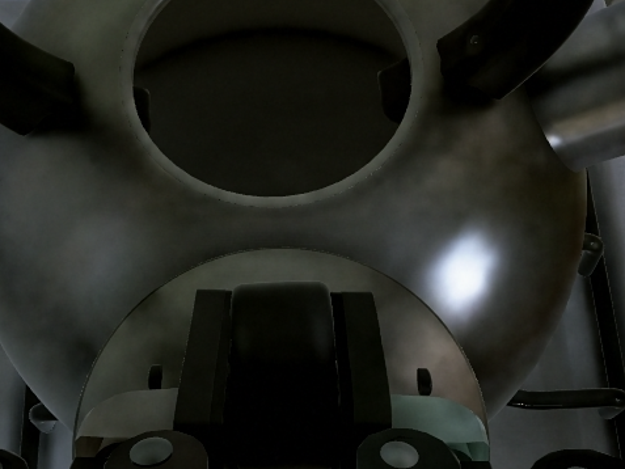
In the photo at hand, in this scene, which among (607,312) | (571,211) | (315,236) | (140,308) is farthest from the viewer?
(607,312)

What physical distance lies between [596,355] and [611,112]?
0.169 m

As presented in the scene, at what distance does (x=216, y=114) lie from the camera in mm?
347

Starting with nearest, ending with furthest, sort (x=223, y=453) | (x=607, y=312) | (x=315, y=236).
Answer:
(x=223, y=453) < (x=315, y=236) < (x=607, y=312)

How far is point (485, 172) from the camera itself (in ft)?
0.690

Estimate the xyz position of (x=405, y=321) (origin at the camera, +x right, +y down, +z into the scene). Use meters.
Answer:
(0.018, 0.017, 0.171)

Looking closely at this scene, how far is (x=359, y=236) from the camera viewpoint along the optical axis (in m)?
0.200

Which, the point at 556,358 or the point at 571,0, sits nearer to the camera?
the point at 571,0

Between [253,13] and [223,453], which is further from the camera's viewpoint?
[253,13]

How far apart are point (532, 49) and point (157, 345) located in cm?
10.4

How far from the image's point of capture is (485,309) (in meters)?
0.213

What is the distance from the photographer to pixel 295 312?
132 millimetres

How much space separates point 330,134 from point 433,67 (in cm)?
13.3

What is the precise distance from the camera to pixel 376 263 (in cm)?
20.0

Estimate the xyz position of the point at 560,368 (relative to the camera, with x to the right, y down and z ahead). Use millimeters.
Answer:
(102, 55, 371)

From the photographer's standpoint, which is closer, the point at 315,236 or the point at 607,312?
the point at 315,236

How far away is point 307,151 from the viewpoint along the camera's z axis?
342mm

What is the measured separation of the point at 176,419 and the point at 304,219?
0.300ft

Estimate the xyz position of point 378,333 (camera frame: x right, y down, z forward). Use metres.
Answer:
(0.010, 0.014, 0.131)

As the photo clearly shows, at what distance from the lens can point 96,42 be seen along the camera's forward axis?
21.5 centimetres

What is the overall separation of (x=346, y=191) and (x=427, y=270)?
1.01 inches

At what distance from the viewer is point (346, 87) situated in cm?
35.2

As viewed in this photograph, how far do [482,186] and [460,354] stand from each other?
5.3 cm
